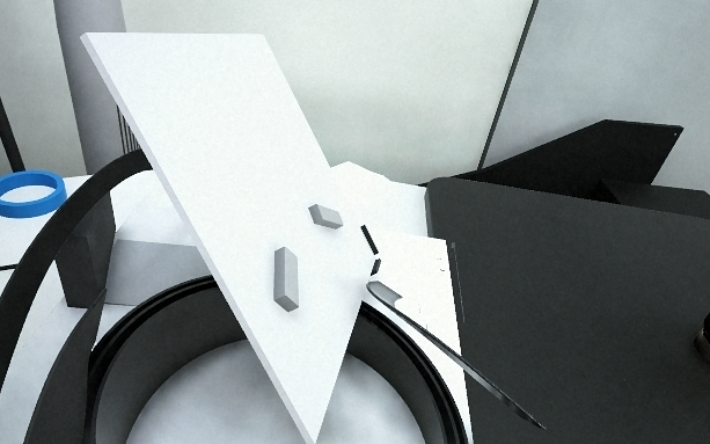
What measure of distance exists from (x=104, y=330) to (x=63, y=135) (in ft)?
4.786

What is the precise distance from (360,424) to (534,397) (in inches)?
9.08

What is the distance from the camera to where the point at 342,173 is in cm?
82.6

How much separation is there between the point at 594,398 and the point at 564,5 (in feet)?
4.378

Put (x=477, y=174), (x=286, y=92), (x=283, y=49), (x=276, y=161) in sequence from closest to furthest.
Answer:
(x=276, y=161) → (x=286, y=92) → (x=283, y=49) → (x=477, y=174)

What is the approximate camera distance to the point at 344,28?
145.0cm

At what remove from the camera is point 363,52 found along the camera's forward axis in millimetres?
1496

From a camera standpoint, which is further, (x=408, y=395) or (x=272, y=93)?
(x=272, y=93)

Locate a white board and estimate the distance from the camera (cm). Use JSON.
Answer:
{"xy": [224, 161], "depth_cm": 25.1}

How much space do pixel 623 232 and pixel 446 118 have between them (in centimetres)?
96.4

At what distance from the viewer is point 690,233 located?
790mm

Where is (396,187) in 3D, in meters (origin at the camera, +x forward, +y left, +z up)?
(0.815, -0.070, 0.057)

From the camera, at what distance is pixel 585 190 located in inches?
68.82

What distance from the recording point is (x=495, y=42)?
4.977ft

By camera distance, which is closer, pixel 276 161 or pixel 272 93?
pixel 276 161

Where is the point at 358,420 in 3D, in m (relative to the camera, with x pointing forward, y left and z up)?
(0.324, -0.002, -0.134)

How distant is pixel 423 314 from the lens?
1.370 feet

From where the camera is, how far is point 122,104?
19.7 cm
